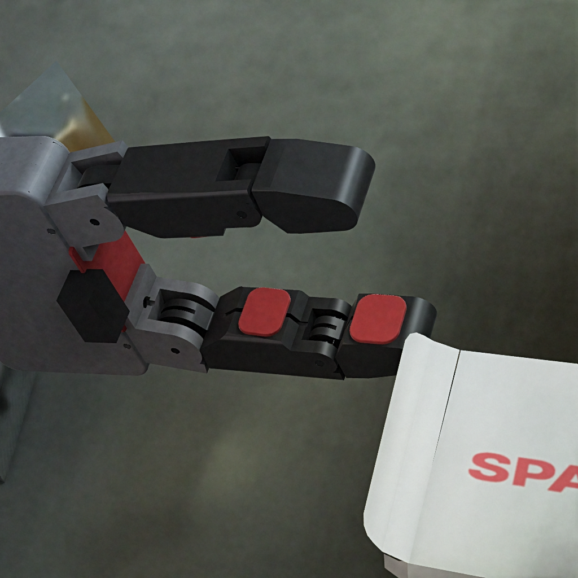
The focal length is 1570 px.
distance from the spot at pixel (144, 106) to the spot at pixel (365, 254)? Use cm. 41 cm
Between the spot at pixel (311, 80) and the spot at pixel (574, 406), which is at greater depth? the spot at pixel (311, 80)
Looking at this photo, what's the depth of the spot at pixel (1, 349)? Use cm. 102 cm
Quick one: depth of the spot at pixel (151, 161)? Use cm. 87 cm
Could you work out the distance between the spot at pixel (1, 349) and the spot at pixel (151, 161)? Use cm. 22 cm
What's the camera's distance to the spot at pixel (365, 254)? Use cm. 190 cm
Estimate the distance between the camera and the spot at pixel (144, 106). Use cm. 211 cm
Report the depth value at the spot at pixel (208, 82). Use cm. 211 cm
